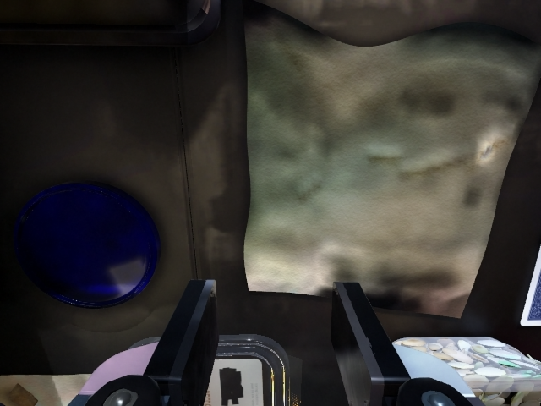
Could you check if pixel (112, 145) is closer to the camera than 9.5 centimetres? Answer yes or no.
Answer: No
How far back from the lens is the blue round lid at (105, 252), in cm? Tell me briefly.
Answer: 20.1 centimetres, roughly.
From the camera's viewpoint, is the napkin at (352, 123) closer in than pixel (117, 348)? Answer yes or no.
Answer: Yes
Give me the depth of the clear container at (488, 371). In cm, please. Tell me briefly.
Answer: Around 19.2 centimetres.
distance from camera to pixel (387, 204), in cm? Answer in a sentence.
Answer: Pixel (387, 204) sits about 20.4 centimetres away.
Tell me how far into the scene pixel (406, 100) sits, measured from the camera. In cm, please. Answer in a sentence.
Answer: It's roughly 18.5 centimetres from the lens.
